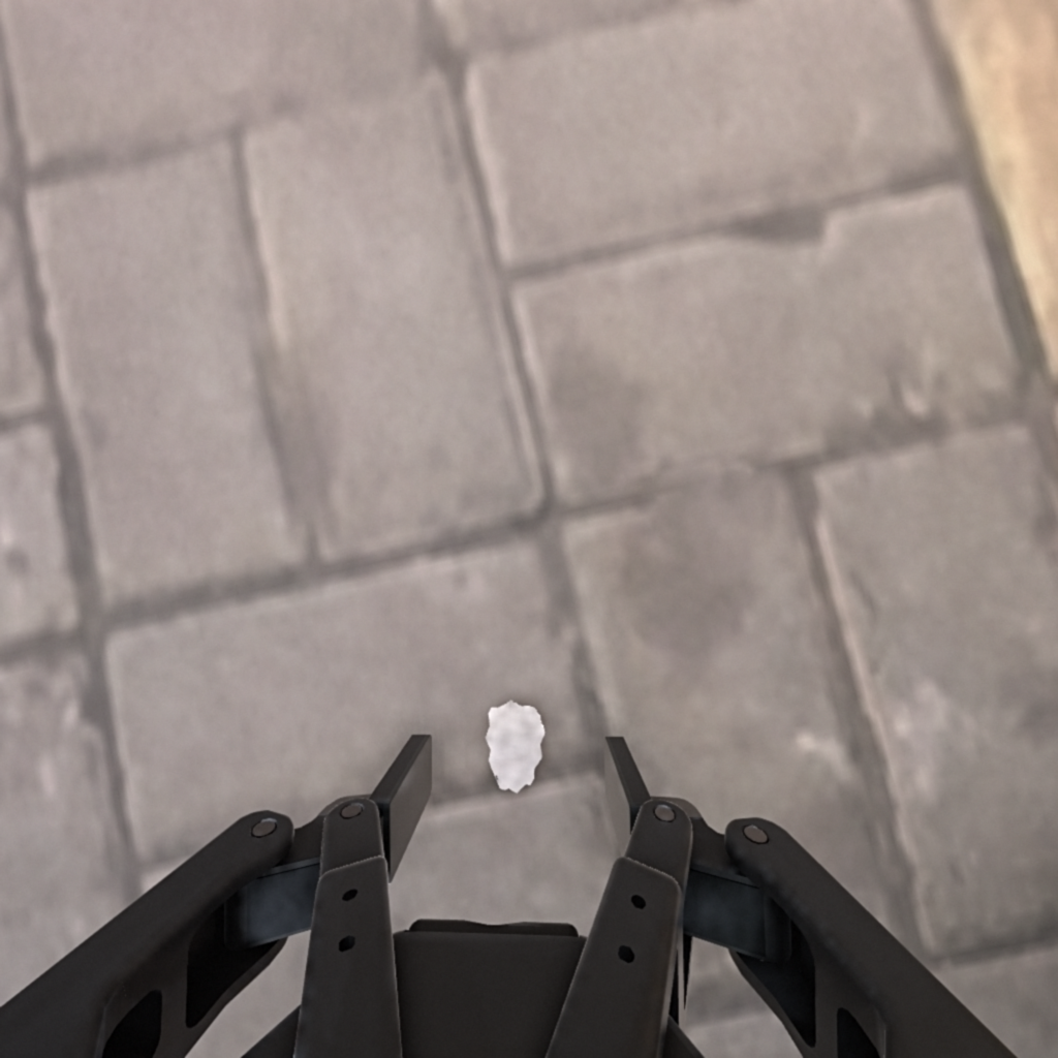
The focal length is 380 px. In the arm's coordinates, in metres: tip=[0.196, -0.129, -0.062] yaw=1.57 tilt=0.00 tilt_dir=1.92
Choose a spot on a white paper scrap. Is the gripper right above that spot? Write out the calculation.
White paper scrap: at (506, 760)
Where the gripper would land: (519, 740)
Error right in the picture ≈ -0.005 m
Error up in the picture ≈ -0.008 m
Picture right, in the arm's axes = (cos(yaw), sin(yaw)) = (cos(1.57), sin(1.57)) = (0.001, 1.000)
Picture up, in the arm's axes = (-sin(yaw), cos(yaw)) = (-1.000, 0.001)
Move = error right · picture right + error up · picture up = -0.005 · (0.001, 1.000) + (-0.008) · (-1.000, 0.001) = (0.008, -0.005) m
Target = tip + move = (0.196, -0.129) + (0.008, -0.005) = (0.204, -0.134) m
Length of the move = √(0.008² + (-0.005)²) = 0.009 m
Lined up (within 0.02 m)? 0.009 < 0.02, so yes
